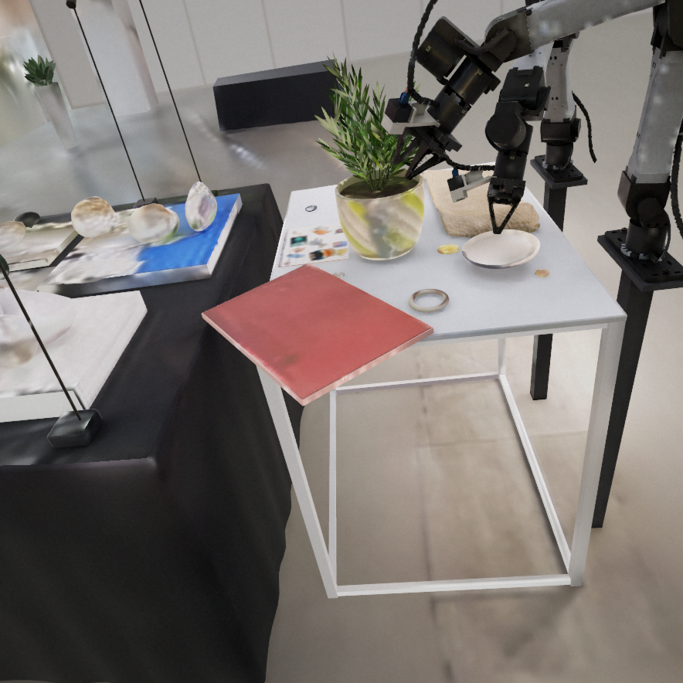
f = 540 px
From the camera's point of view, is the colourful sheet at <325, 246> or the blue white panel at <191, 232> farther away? The blue white panel
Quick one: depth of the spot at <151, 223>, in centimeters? Approximately 136.6 cm
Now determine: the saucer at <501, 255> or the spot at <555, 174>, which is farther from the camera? The spot at <555, 174>
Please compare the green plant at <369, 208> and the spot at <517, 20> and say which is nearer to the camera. The spot at <517, 20>
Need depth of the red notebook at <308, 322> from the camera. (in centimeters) Approximately 96.8 cm
